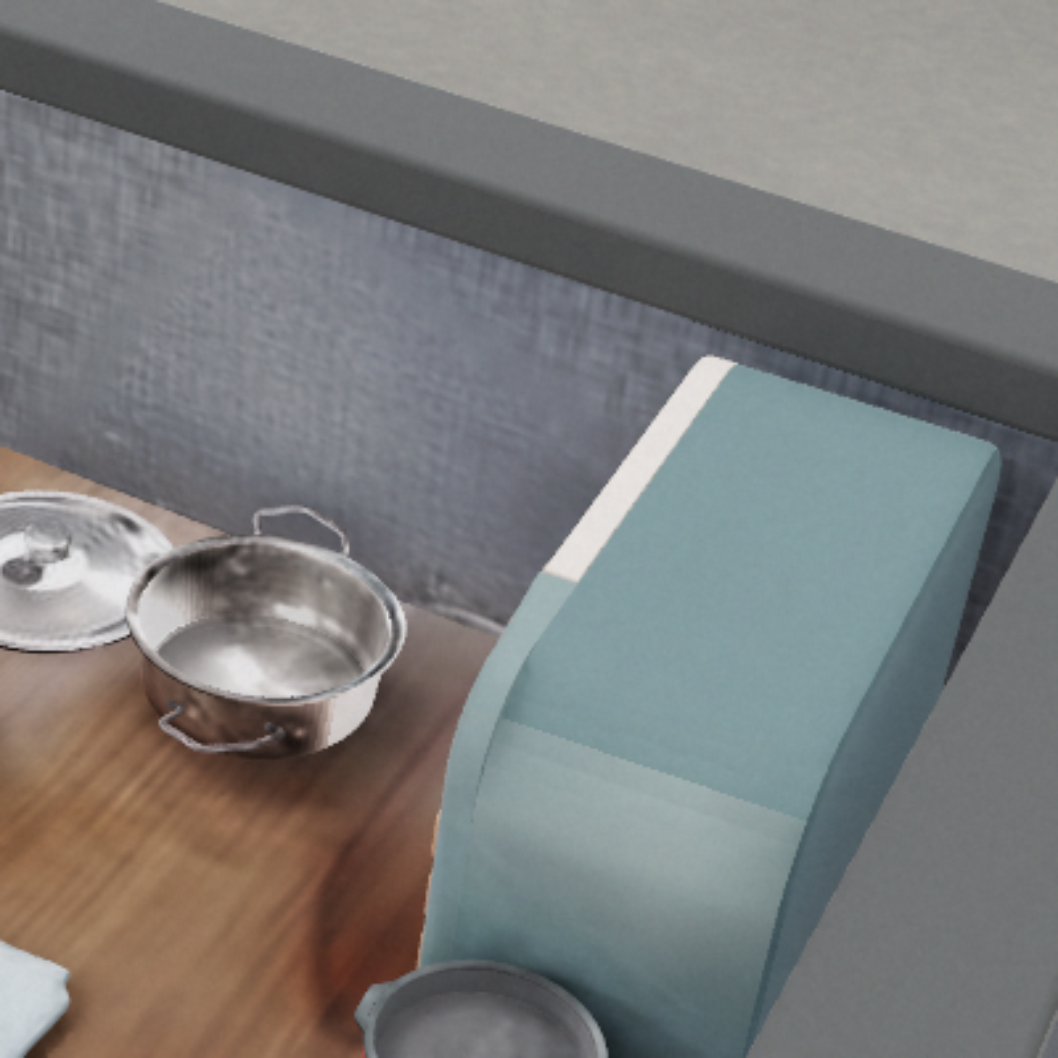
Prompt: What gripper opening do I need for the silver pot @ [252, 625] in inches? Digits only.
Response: 3.6

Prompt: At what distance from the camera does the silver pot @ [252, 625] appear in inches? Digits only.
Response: 38.6

